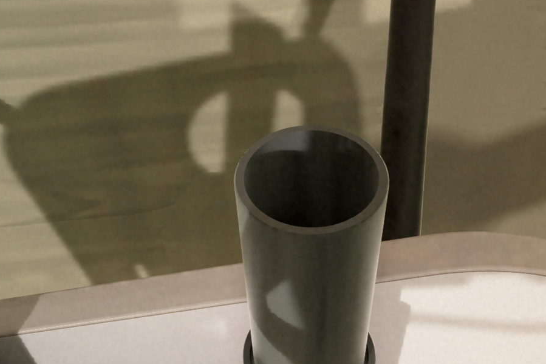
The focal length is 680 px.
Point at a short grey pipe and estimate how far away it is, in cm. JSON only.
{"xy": [303, 338], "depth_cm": 13.1}
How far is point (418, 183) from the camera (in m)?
0.261
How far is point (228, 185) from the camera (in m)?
0.499
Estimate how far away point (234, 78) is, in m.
0.425
